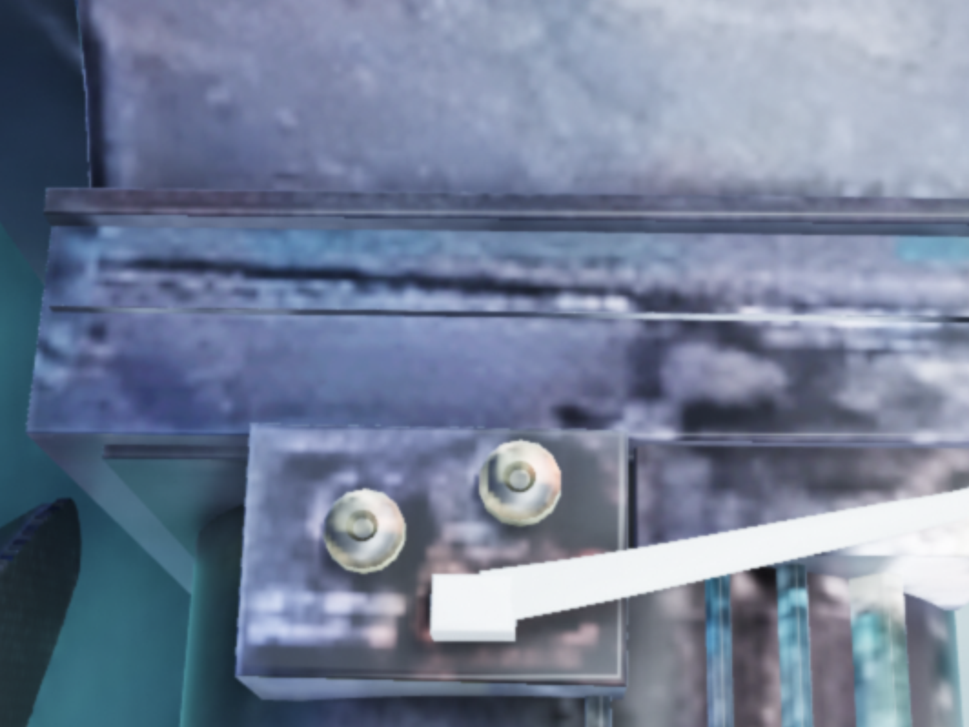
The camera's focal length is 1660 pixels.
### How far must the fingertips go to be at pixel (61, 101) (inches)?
roughly 2.3 in

